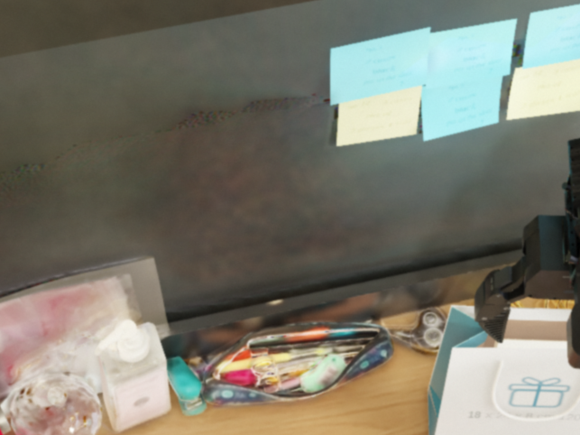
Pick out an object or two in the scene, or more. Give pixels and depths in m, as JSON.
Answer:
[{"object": "teal stapler", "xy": [177, 377], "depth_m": 1.887}, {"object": "navy pencil case", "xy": [383, 343], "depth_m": 1.920}, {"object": "pump bottle", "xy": [130, 392], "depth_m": 1.803}, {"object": "cut glass jar", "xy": [69, 424], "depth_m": 1.796}]

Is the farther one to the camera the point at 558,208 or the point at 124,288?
the point at 558,208

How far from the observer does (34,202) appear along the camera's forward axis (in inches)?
65.15

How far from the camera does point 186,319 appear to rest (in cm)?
192.9

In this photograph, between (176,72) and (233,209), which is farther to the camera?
(233,209)

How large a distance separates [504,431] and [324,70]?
45.9 cm

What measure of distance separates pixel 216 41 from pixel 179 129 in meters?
0.131

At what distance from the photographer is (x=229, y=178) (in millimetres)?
1696

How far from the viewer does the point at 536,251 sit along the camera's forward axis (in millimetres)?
1547

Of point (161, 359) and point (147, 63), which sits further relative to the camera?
point (161, 359)

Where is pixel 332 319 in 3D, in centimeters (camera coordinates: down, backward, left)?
(11.0, -193.5, -4.5)

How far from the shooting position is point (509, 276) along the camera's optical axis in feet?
5.233

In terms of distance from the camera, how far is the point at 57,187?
5.383 ft

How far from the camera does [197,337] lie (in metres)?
1.893

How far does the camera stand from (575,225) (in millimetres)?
1447

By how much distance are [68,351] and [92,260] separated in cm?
11.2

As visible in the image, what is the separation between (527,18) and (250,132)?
0.268 metres

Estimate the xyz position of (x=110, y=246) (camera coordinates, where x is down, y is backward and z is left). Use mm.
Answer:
(29, -1757, 175)
